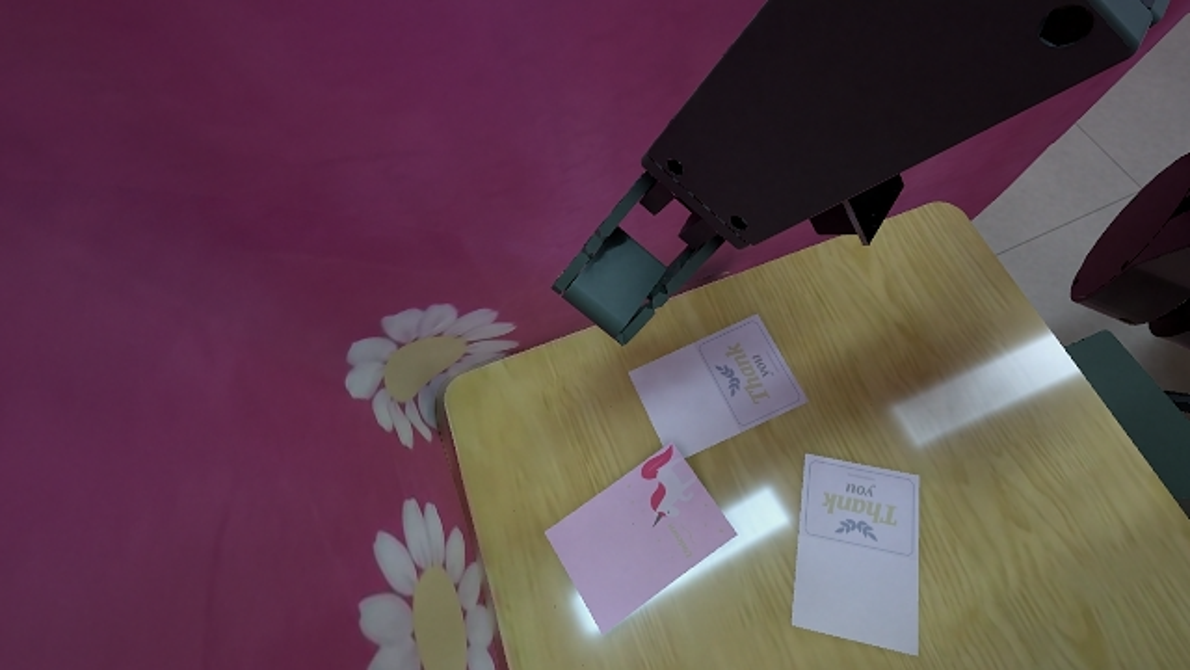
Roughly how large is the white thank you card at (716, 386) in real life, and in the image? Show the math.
True size ≈ 14.0 cm
Edges: (649, 418), (782, 357)
Apparent size = sqrt((782 - 649)^2 + (418 - 357)^2) = 146 px
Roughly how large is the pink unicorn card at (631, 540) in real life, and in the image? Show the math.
True size ≈ 14.0 cm
Edges: (572, 583), (705, 489)
Apparent size = sqrt((705 - 572)^2 + (583 - 489)^2) = 163 px
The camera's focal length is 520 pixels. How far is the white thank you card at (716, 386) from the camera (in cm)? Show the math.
Distance = focal length * true size / apparent size = 520 * 14.0 / 146 = 49.9 cm
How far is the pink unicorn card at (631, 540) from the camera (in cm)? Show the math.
Distance = focal length * true size / apparent size = 520 * 14.0 / 163 = 44.7 cm
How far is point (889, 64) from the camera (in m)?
0.084
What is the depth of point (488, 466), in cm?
49.3
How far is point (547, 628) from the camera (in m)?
0.441
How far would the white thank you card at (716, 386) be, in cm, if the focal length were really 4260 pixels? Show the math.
Distance = focal length * true size / apparent size = 4260 * 14.0 / 146 = 408.5 cm
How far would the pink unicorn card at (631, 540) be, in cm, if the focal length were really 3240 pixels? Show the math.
Distance = focal length * true size / apparent size = 3240 * 14.0 / 163 = 278.3 cm
